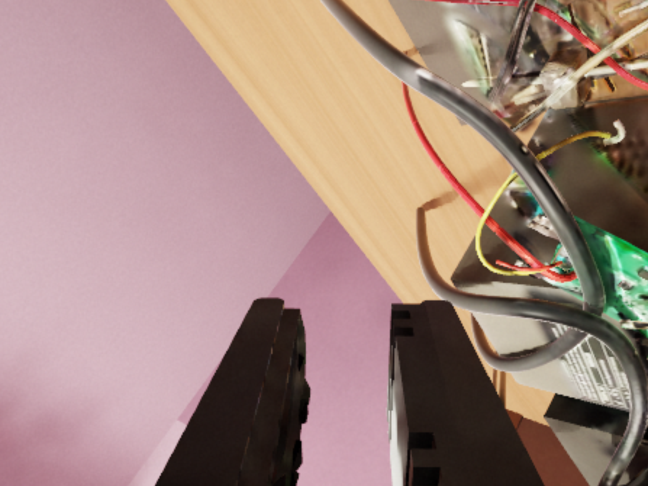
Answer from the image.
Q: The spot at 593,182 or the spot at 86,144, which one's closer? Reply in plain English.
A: For the spot at 86,144 versus the spot at 593,182, closer to the camera is the spot at 593,182.
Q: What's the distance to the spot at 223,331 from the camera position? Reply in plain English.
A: From the viewpoint of this photo, the spot at 223,331 is 105.8 cm away.
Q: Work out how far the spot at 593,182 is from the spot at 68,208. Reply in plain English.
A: The spot at 593,182 and the spot at 68,208 are 72.5 cm apart.
